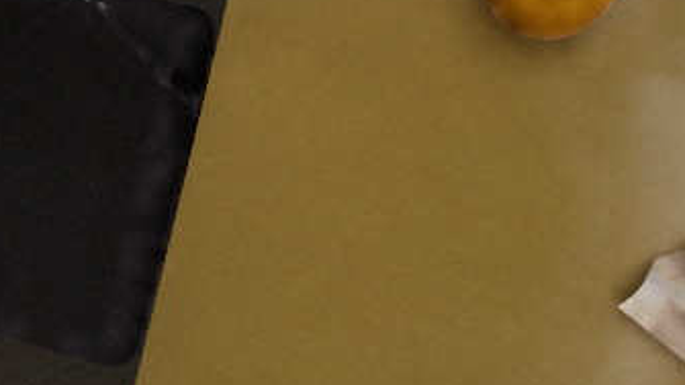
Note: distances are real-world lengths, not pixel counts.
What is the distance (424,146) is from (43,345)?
0.578 metres

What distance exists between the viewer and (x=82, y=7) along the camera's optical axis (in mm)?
636

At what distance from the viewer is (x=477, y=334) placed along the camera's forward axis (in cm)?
31.7

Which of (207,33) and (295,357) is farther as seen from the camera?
(207,33)

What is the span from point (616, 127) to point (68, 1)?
2.073 feet

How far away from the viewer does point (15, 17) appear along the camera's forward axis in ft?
2.135

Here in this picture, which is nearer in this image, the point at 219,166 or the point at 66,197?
the point at 219,166

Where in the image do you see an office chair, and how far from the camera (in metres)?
(27,111), 0.657 metres

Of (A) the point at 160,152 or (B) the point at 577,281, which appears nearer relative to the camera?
(B) the point at 577,281

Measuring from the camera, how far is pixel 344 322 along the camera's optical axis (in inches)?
12.97

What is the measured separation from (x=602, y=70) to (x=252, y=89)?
21.3 cm

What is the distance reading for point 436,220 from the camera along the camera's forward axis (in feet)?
1.036

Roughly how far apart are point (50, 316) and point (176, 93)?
12.28 inches

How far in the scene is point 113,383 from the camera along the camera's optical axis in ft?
4.856

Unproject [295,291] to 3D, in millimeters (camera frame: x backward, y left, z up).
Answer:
(-333, 27, -58)

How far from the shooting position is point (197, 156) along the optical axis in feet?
1.105

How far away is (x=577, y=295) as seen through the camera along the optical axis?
306 mm

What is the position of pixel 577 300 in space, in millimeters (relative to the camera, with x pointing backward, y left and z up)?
(-306, -138, -61)
